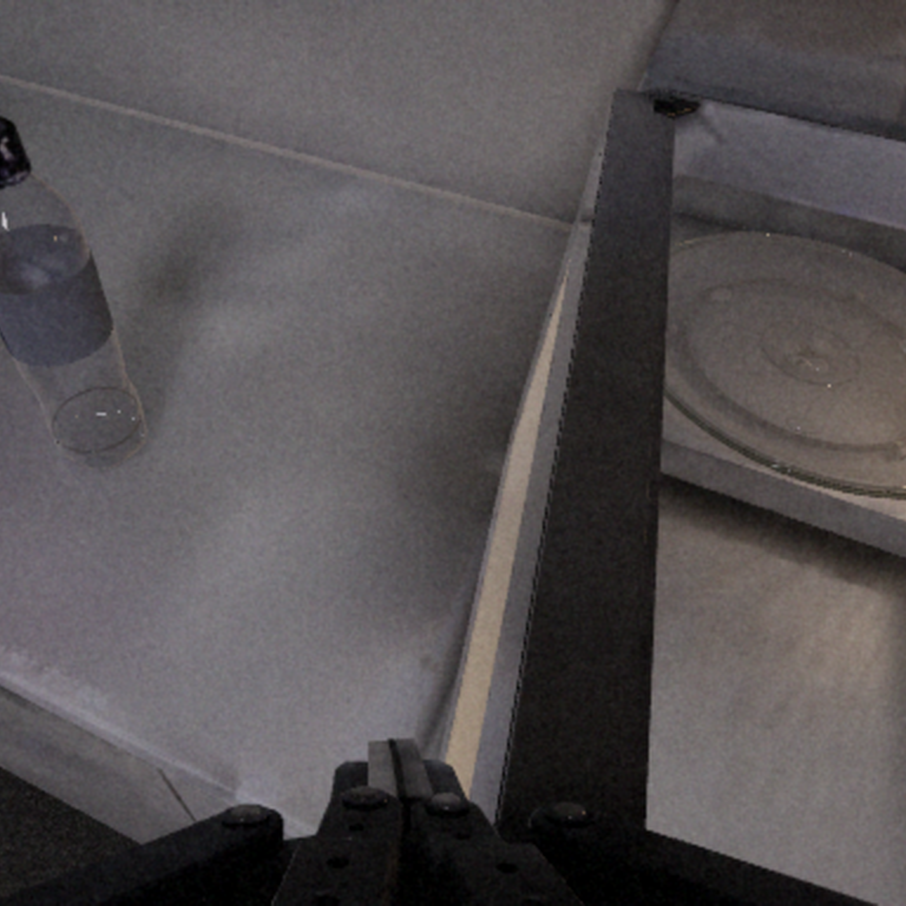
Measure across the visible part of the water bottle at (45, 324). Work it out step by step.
Physical size ≈ 6.0 cm
Endpoints: (2, 339), (108, 304)
Apparent size = √((108 − 2)² + (339 − 304)²) = 112 px
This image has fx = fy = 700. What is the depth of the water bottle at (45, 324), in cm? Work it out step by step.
Depth = focal length × physical size ÷ apparent size = 700 × 6.0 ÷ 112 = 37.5 cm
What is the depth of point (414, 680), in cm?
39.9
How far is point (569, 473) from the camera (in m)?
0.173
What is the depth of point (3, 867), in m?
1.110
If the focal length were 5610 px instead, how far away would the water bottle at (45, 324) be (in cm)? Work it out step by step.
Depth = focal length × physical size ÷ apparent size = 5610 × 6.0 ÷ 112 = 300.5 cm
